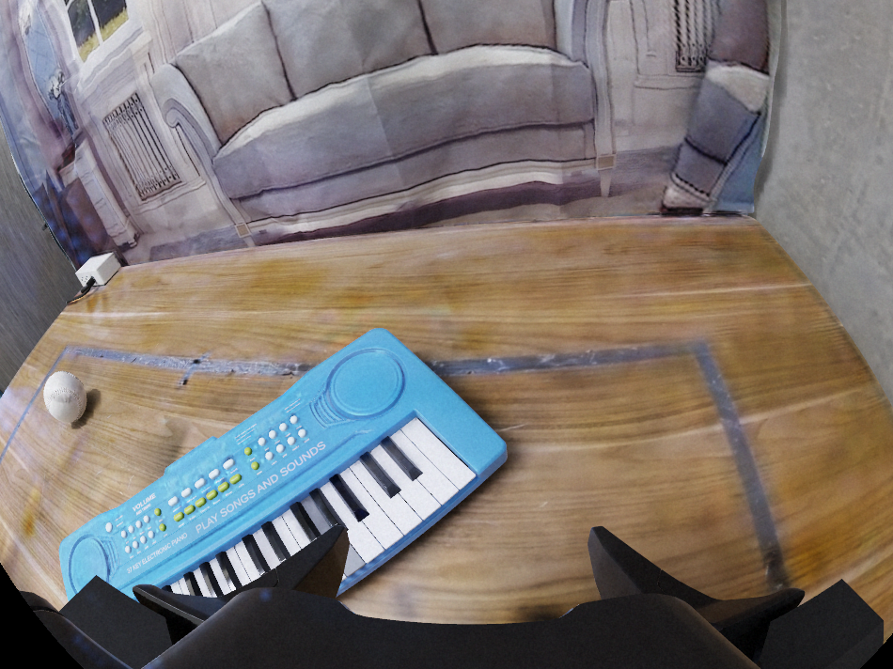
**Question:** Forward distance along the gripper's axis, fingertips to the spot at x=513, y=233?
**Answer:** It's 426 millimetres.

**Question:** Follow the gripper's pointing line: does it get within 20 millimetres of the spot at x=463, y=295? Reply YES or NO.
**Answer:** NO

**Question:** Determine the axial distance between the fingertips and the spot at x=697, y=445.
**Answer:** About 135 millimetres.

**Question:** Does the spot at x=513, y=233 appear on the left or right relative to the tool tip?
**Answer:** Right.

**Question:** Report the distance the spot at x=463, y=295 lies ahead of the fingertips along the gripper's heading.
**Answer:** 328 millimetres in the pointing direction.

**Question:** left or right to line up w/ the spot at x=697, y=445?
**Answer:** Right, as far as I can tell.

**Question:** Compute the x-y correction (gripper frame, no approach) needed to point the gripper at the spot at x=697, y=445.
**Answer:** Go 187 millimetres right and 55 millimetres down.

